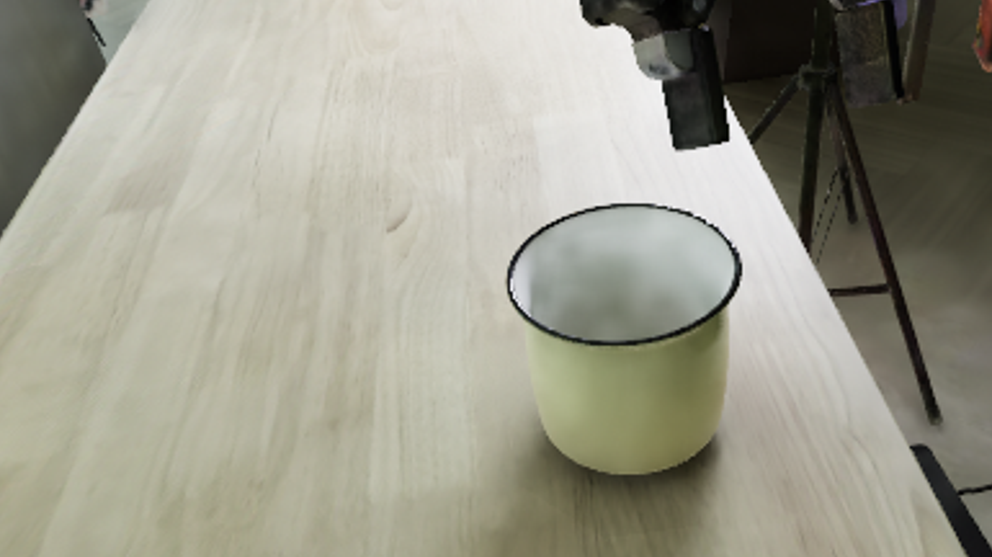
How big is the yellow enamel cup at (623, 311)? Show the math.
True size ≈ 12.0 cm
Opposite edges: (623, 203), (623, 474)
Size in pixels = 474 − 203 = 271 px
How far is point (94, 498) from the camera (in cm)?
44.0
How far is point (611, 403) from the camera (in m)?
0.371
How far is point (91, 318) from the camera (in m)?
0.550
